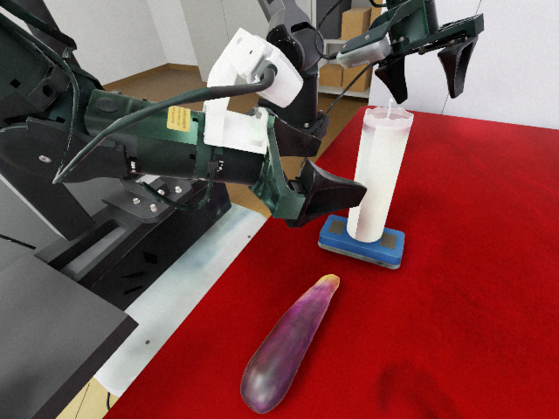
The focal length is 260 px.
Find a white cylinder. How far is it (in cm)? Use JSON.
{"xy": [382, 160], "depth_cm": 27.4}
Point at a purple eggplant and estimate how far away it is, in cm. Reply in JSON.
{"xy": [268, 392], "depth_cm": 22.1}
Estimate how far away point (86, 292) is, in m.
0.29
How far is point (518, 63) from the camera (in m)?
0.57
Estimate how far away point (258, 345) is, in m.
0.29
